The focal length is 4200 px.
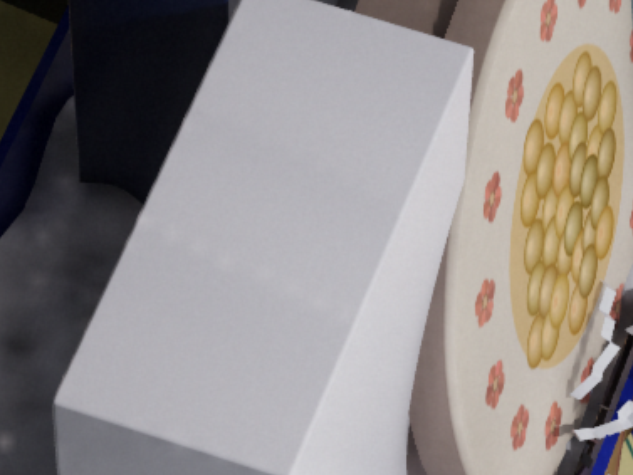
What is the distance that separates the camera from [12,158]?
1094mm

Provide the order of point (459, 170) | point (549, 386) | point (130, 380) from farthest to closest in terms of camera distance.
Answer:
point (549, 386), point (459, 170), point (130, 380)

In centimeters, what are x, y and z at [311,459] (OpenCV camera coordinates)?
(-0.1, 4.6, 87.0)

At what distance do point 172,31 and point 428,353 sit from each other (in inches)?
4.55

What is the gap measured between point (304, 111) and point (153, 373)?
0.07 meters

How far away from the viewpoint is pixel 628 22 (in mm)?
1051

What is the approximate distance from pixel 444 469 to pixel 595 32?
4.62 inches

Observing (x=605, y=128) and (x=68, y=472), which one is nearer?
(x=68, y=472)

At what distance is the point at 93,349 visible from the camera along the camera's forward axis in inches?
34.26

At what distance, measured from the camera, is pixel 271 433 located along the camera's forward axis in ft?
2.82

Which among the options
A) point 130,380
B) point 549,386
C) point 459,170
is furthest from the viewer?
point 549,386

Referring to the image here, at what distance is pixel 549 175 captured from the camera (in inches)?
39.84

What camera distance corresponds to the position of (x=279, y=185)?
894 mm

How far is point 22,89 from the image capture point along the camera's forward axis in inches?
50.02

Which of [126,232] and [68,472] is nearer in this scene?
[68,472]

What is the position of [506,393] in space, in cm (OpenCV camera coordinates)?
(4.5, 3.7, 100.5)

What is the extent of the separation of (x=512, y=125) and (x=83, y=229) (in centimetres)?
15.6

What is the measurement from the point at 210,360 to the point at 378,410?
77 millimetres

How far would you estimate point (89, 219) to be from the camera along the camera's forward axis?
1094mm

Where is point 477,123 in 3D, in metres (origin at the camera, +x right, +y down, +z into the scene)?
(0.037, -0.026, 0.958)

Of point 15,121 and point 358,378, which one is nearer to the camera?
point 358,378

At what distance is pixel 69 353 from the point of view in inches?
41.90

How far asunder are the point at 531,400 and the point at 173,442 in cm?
18.3
